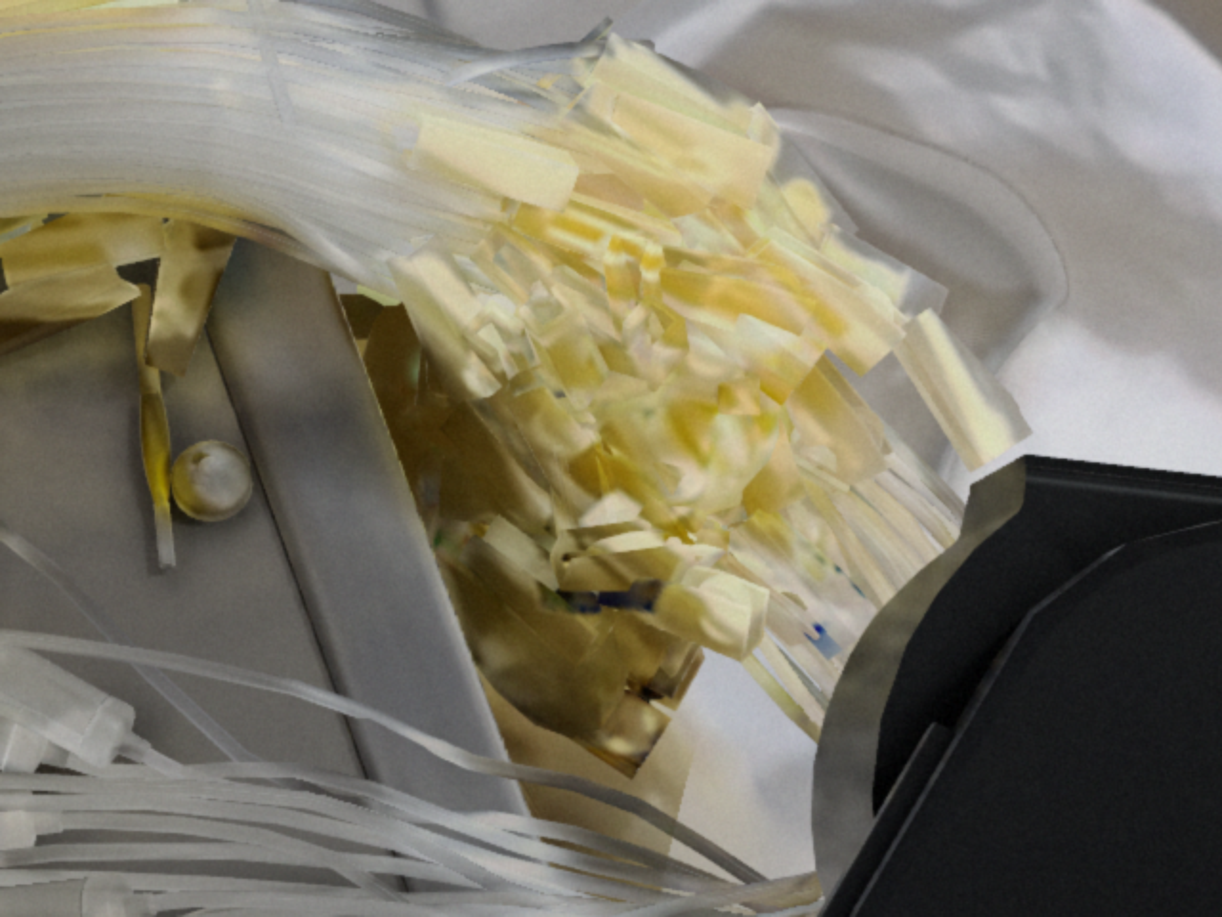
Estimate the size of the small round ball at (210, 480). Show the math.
Physical size ≈ 1.7 cm
Edges: (210, 441), (210, 521)
Size in pixels = 521 - 441 = 80 px
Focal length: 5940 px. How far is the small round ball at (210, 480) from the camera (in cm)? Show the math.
Distance = focal length · physical size / size in pixels = 5940 · 1.7 / 80 = 126.2 cm
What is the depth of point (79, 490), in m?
1.248
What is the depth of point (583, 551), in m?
1.233
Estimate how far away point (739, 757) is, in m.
1.682
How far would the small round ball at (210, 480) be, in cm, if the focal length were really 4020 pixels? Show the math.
Distance = focal length · physical size / size in pixels = 4020 · 1.7 / 80 = 85.4 cm
